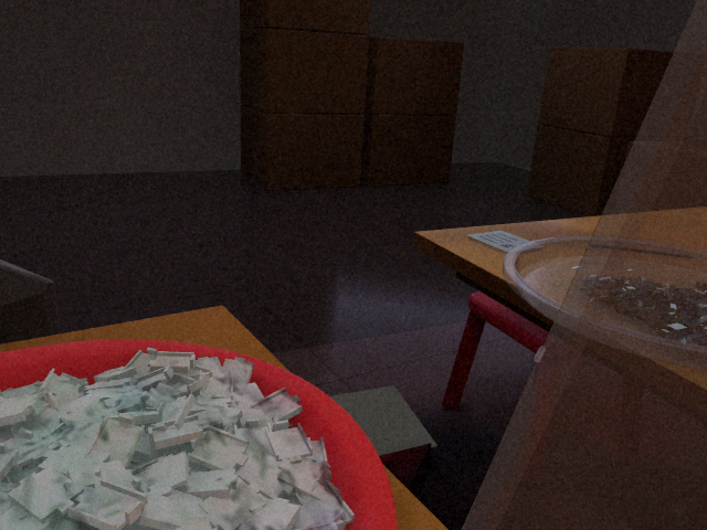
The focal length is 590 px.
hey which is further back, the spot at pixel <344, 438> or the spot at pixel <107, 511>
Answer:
The spot at pixel <344, 438>.
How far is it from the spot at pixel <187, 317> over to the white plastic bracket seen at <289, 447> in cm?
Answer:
19.1 cm.
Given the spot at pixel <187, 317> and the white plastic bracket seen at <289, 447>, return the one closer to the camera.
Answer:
The white plastic bracket seen at <289, 447>.
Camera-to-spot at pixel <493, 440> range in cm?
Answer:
116.8 cm.
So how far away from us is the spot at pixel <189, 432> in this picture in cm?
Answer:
21.5 cm.
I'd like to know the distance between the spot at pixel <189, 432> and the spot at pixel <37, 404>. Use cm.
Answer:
5.6 cm.
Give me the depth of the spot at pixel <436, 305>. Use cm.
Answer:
179.4 cm.
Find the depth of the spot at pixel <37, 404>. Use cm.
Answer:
21.3 cm.
